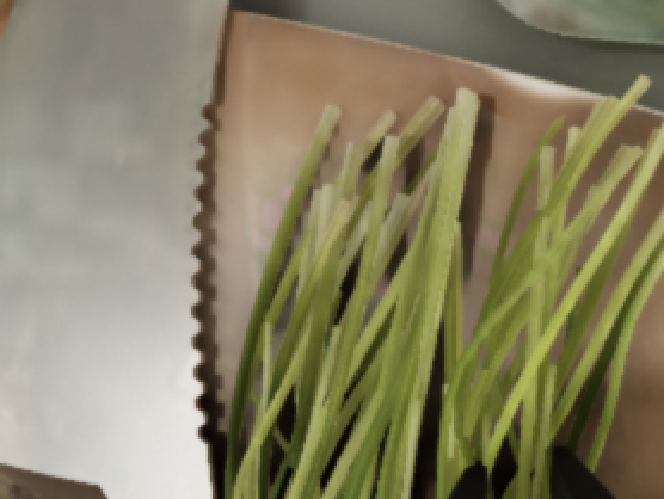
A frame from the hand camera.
The camera sees the cleaver knife at (91, 194) at a depth of 14.1cm.
Checking pixel (158, 91) against pixel (505, 457), the farther from the camera turns out to be pixel (158, 91).
Measured from the camera, pixel (409, 404) is 10.4cm away.
The distance between the lens and pixel (498, 5) is 14.9cm.
The distance from the camera to pixel (517, 349) comes out to 11.0cm.
